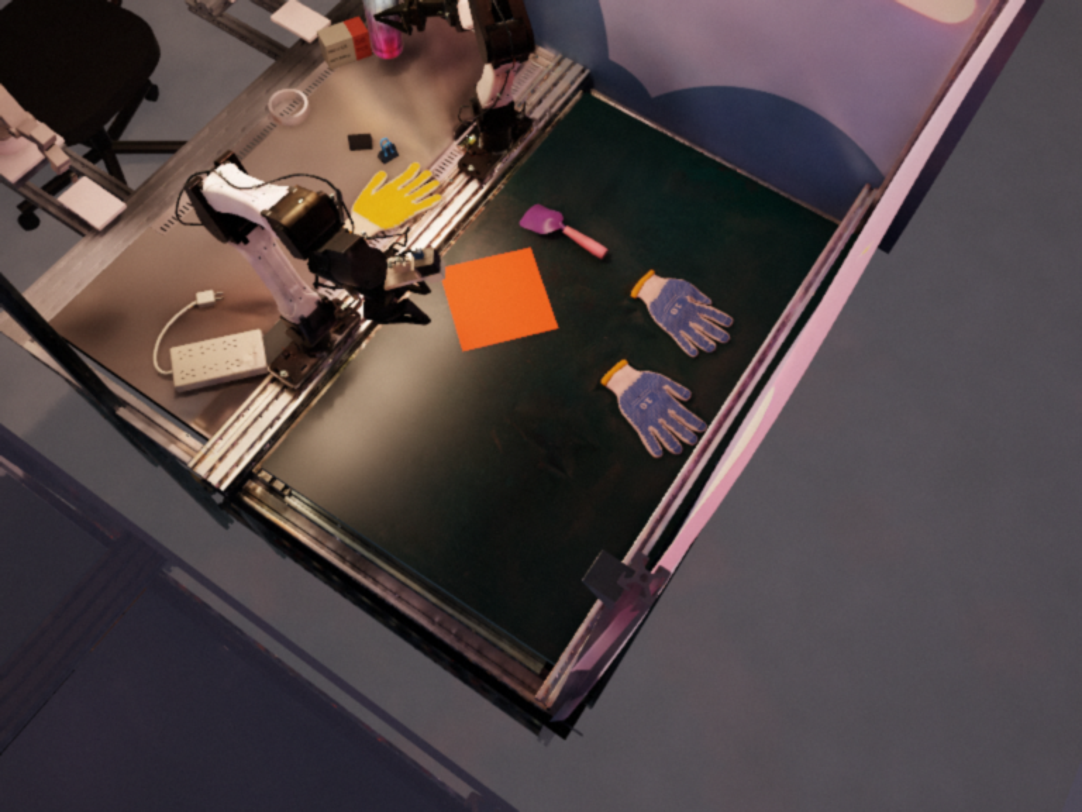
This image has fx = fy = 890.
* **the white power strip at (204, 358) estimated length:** 18 cm
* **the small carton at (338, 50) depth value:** 201 cm
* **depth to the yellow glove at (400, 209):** 189 cm
